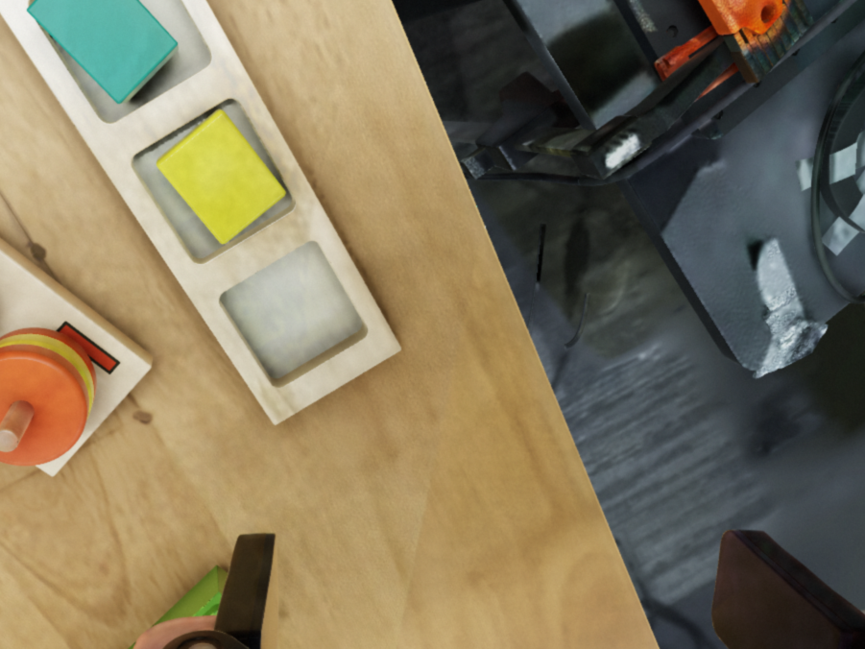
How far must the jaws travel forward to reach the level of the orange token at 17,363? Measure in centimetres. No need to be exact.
Around 8 cm forward.
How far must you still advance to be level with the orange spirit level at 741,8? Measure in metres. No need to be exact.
Roughly 0.26 m ahead of the tips.
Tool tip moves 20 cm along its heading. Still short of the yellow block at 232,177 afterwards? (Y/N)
N
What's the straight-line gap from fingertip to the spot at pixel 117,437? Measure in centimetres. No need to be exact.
approx 17 cm
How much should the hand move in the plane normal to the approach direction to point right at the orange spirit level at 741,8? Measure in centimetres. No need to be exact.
The sideways and vertical offset from the gripper's axis to the orange spirit level at 741,8 is 16 cm right and 15 cm up.
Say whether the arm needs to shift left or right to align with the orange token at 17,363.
My answer: left.
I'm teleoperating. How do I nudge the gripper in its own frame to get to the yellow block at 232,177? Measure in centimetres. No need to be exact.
It's 6 cm left, 7 cm up and 11 cm forward.
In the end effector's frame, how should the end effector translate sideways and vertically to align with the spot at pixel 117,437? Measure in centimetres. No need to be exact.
Aligning the claw with the spot at pixel 117,437 in the gripper frame takes 11 cm left and 2 cm down.
